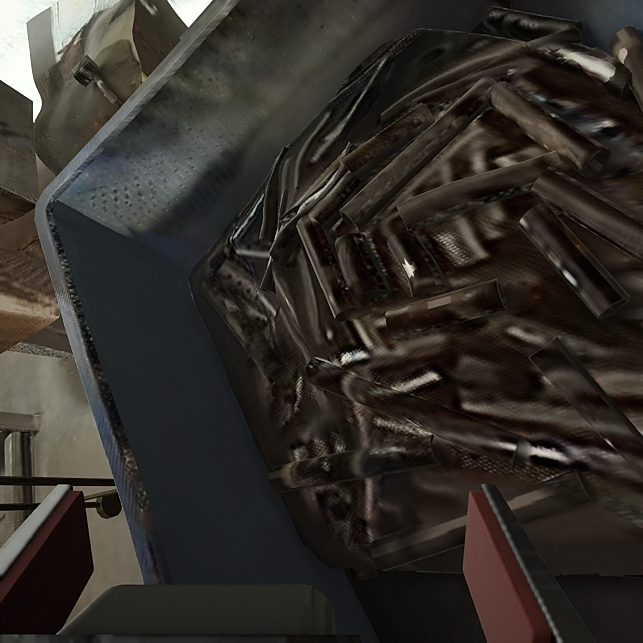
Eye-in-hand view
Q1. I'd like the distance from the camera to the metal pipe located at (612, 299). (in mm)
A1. about 221 millimetres

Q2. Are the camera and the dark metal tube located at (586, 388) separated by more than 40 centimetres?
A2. nope

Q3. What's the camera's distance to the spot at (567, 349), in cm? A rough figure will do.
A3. about 24 centimetres

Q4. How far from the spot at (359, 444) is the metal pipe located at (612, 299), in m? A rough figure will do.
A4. about 0.14 metres

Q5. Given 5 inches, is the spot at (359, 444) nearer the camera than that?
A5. nope

